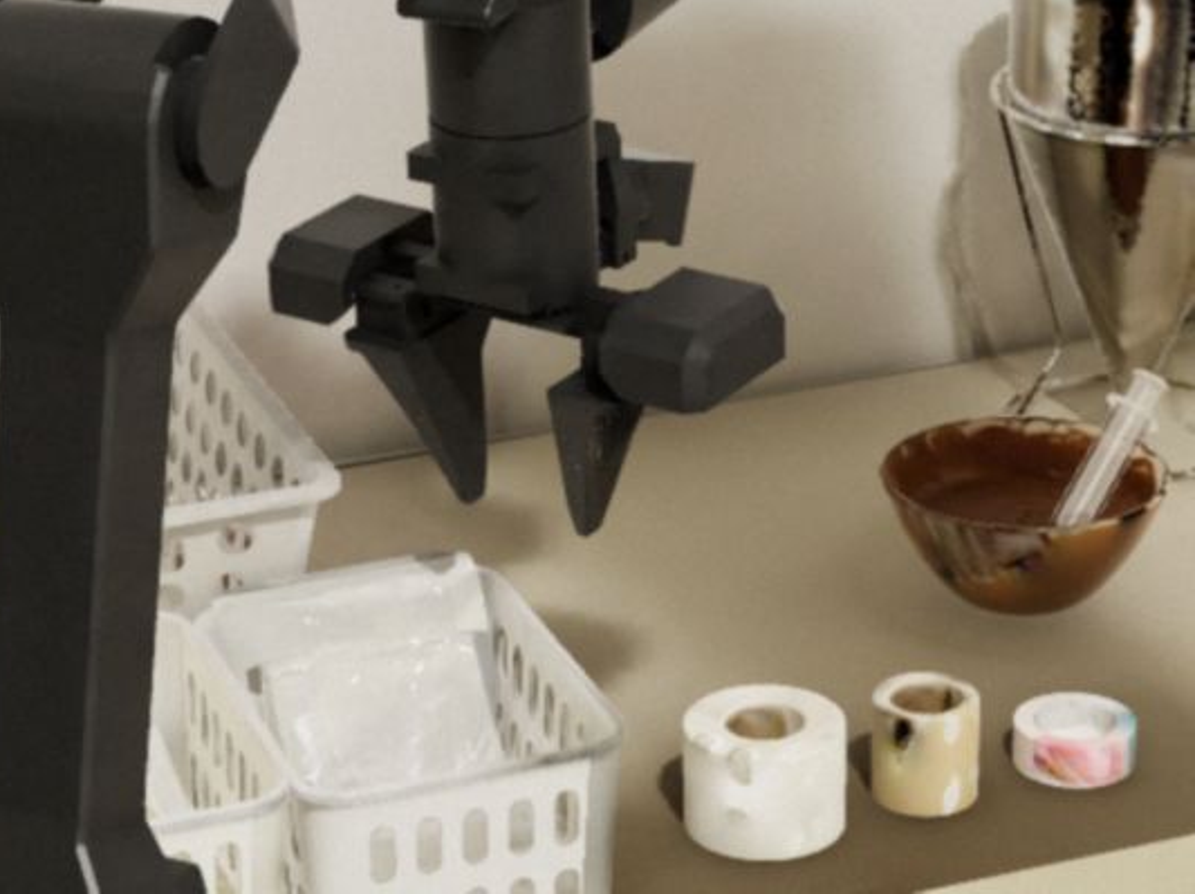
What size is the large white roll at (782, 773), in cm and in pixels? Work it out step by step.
Physical span ≈ 5.9 cm
Edge pixels: (683, 773), (844, 773)
Span in pixels = 844 − 683 = 161 px
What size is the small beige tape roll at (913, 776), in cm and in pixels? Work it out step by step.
Physical span ≈ 5.6 cm
Edge pixels: (925, 672), (925, 817)
Span in pixels = 817 − 672 = 145 px
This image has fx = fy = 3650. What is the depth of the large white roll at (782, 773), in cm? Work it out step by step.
Distance from the camera = focal length × physical span ÷ span in pixels = 3650 × 5.9 ÷ 161 = 133.8 cm
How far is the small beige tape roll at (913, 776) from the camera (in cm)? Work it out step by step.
Distance from the camera = focal length × physical span ÷ span in pixels = 3650 × 5.6 ÷ 145 = 141.0 cm
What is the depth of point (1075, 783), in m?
1.376
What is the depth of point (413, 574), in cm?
138.2
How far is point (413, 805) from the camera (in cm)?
123.8
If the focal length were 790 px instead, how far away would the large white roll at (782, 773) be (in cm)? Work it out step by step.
Distance from the camera = focal length × physical span ÷ span in pixels = 790 × 5.9 ÷ 161 = 29.0 cm
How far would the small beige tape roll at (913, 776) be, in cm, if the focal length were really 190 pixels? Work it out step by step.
Distance from the camera = focal length × physical span ÷ span in pixels = 190 × 5.6 ÷ 145 = 7.3 cm
